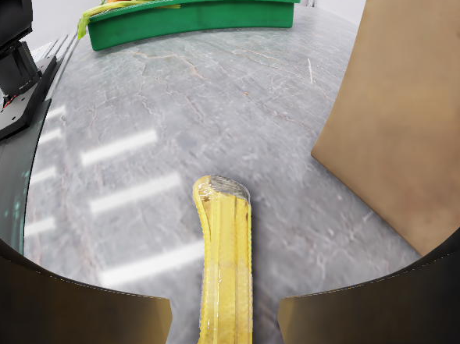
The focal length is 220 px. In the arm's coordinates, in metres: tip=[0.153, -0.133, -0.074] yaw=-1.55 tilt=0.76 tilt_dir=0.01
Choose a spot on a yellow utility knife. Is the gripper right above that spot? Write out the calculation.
Yellow utility knife: at (223, 228)
Spot straight below the gripper: (224, 309)
Error right in the image ≈ 0.000 m
Error up in the image ≈ 0.040 m
Image right, in the arm's axes = (cos(yaw), sin(yaw)) = (cos(-1.55), sin(-1.55)) = (0.021, -1.000)
Image up, in the arm's axes = (-sin(yaw), cos(yaw)) = (1.000, 0.021)
Move = error right × image right + error up × image up = 0.000 × (0.021, -1.000) + 0.040 × (1.000, 0.021) = (0.040, 0.001) m
New position = tip + move = (0.153, -0.133) + (0.040, 0.001) = (0.193, -0.132) m
Length of the move = √(0.040² + 0.001²) = 0.040 m
Lined up (within 0.02 m)? 0.040 ≥ 0.02, so no
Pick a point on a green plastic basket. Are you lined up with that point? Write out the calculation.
Green plastic basket: at (163, 19)
Spot straight below the gripper: (224, 309)
Error right in the image ≈ -0.093 m
Error up in the image ≈ 0.345 m
Image right, in the arm's axes = (cos(yaw), sin(yaw)) = (cos(-1.55), sin(-1.55)) = (0.021, -1.000)
Image up, in the arm's axes = (-sin(yaw), cos(yaw)) = (1.000, 0.021)
Move = error right × image right + error up × image up = -0.093 × (0.021, -1.000) + 0.345 × (1.000, 0.021) = (0.343, 0.100) m
New position = tip + move = (0.153, -0.133) + (0.343, 0.100) = (0.496, -0.033) m
Length of the move = √(0.343² + 0.100²) = 0.357 m
Lined up (within 0.02 m)? 0.357 ≥ 0.02, so no
